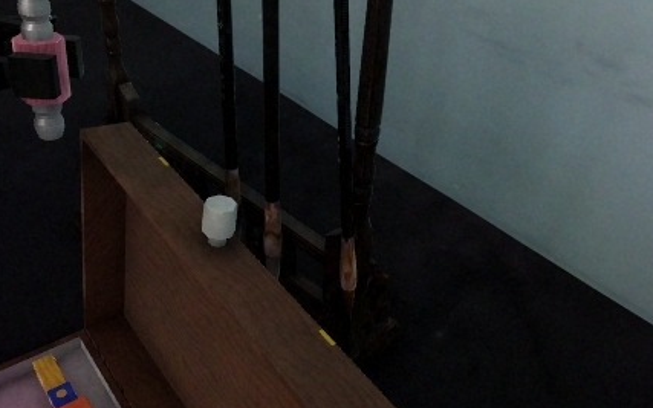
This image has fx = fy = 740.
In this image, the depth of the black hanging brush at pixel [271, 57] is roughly 39 cm.
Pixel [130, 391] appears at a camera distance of 48 cm.
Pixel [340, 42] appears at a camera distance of 36 cm.
